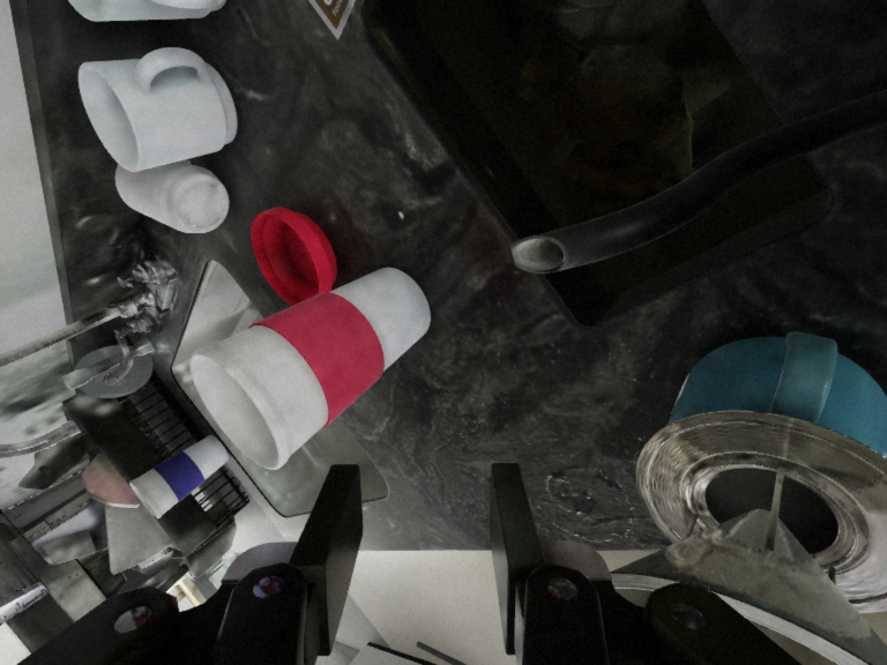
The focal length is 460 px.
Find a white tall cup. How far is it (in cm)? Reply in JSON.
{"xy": [269, 378], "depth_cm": 26.6}
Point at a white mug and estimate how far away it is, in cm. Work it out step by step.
Pixel: (159, 113)
Edges: (90, 122), (228, 87)
Span in pixels = sqrt((228 - 90)^2 + (122 - 87)^2) = 142 px
Real span: about 11.4 cm
Depth = focal length * real span / span in pixels = 460 * 11.4 / 142 = 36.9 cm
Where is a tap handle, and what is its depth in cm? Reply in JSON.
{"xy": [141, 290], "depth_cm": 57.9}
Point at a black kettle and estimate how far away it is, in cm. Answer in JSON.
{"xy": [536, 248], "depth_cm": 12.7}
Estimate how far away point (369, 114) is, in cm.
31.7
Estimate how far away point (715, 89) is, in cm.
42.1
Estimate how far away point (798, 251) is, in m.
0.21
